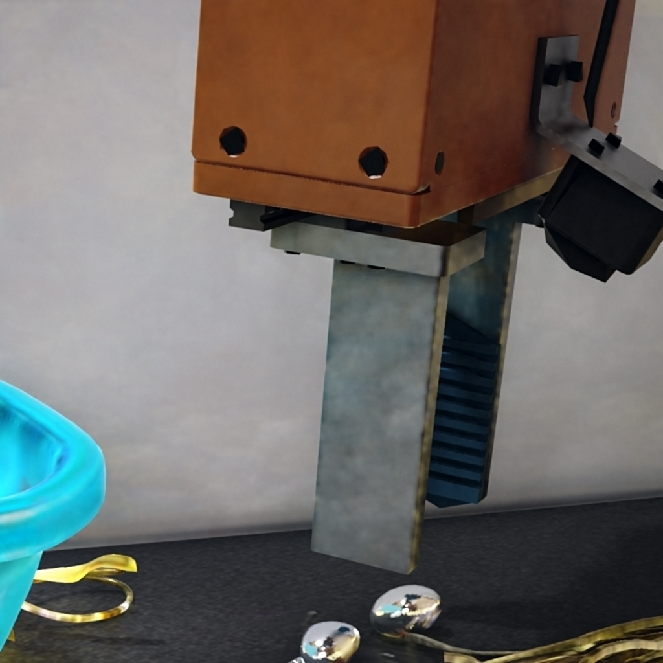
> how far between the yellow bow seen at [109, 561] and the point at [34, 465]
a: 1.4 inches
b: 3.0 inches
b: 3.0 inches
> Kindly provide the distance between the point at [641, 313] and the point at [368, 535].
a: 1.7 inches
b: 7.3 inches
c: 3.5 inches
d: 0.8 inches
b: 7.3 inches
> please estimate depth for the yellow bow seen at [109, 561]
a: 6.8 inches
b: 1.5 inches
c: 3.2 inches
d: 14.5 inches
d: 14.5 inches
> Does the point at [280, 505] lie beyond 43 inches of the camera?
a: No
b: Yes
a: No
> depth of the point at [166, 641]
a: 21.9 inches
b: 14.8 inches
c: 10.0 inches
b: 14.8 inches
> As seen in the photo, which lies farther from the camera: the point at [641, 313] or the point at [368, 535]?
a: the point at [368, 535]
b: the point at [641, 313]
b: the point at [641, 313]
> Is the point at [19, 134] less than 40 inches from the camera?
a: No
b: Yes
b: Yes
> Is the point at [519, 412] more in the foreground than the point at [34, 465]?
a: Yes
b: No
b: No
